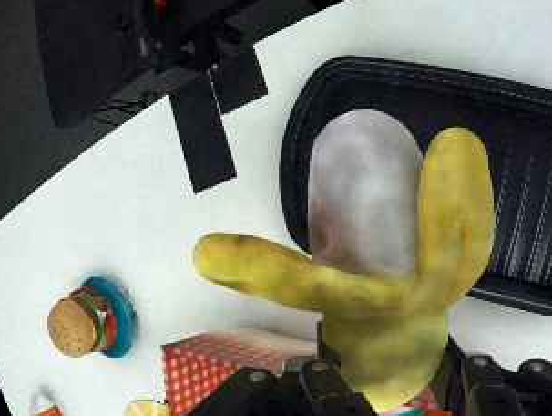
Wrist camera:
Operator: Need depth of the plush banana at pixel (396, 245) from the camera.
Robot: Around 114 mm.
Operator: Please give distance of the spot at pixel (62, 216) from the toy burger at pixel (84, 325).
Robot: Around 157 mm.
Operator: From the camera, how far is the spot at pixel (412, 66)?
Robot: Around 268 mm.
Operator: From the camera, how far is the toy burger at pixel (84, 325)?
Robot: Around 391 mm.
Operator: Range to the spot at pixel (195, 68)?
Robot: Around 388 mm.
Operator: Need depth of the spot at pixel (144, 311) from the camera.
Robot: Around 424 mm.
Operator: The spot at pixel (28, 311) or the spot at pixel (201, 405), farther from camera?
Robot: The spot at pixel (28, 311).
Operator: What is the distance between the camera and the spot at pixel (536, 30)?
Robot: Around 252 mm.
